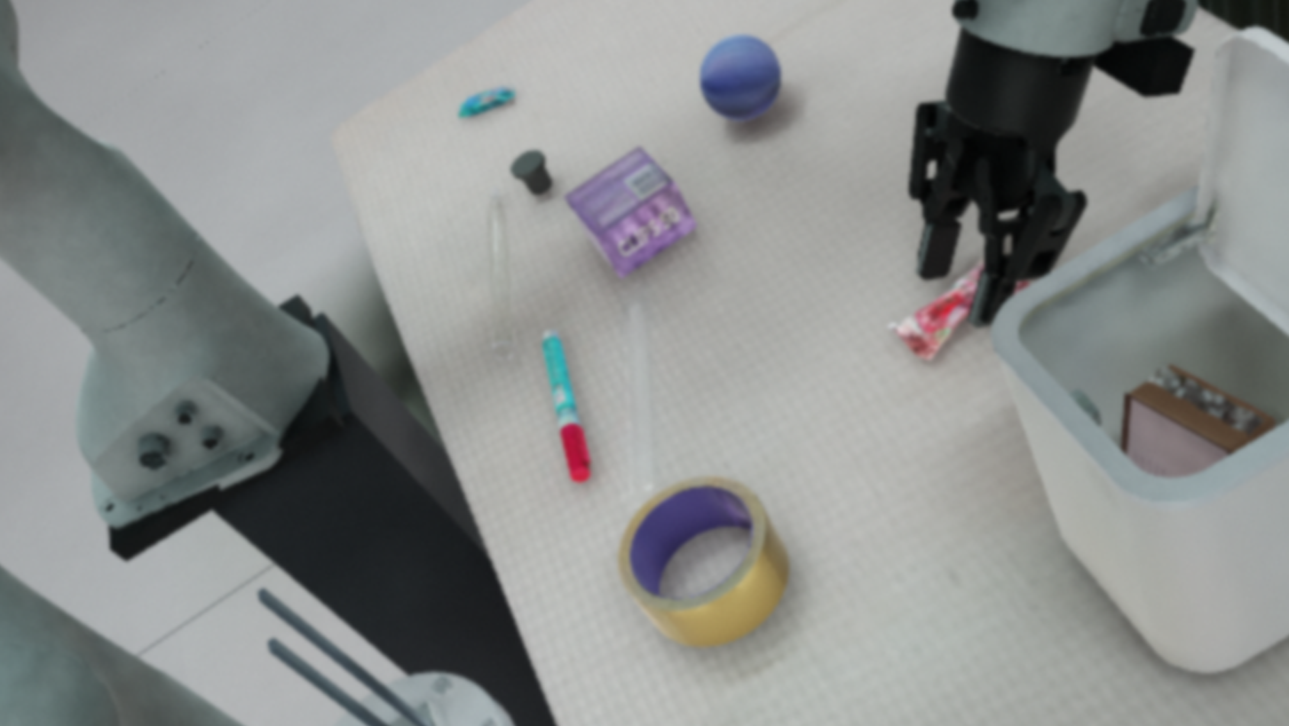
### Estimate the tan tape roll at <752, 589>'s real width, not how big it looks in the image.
3.5 in

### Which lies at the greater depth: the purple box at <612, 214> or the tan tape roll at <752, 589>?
the purple box

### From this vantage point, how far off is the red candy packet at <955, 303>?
30.9 in

